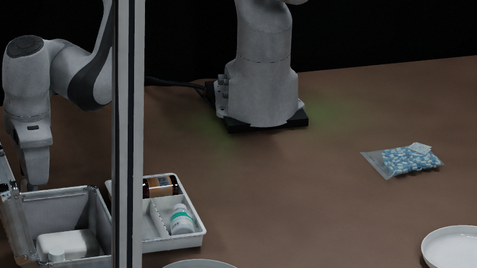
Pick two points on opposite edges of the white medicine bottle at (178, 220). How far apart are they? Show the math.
Real size ~ 4.6 cm
Edge pixels: (169, 222), (193, 219)
Size in pixels = sqrt((193 - 169)**2 + (222 - 219)**2) = 24 px
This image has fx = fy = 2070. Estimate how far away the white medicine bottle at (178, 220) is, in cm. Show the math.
Distance = focal length * real size / size in pixels = 2070 * 4.6 / 24 = 396.8 cm
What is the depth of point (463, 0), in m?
4.499
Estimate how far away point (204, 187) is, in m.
4.053
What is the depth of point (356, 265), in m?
3.819
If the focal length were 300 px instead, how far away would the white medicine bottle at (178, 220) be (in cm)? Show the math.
Distance = focal length * real size / size in pixels = 300 * 4.6 / 24 = 57.5 cm
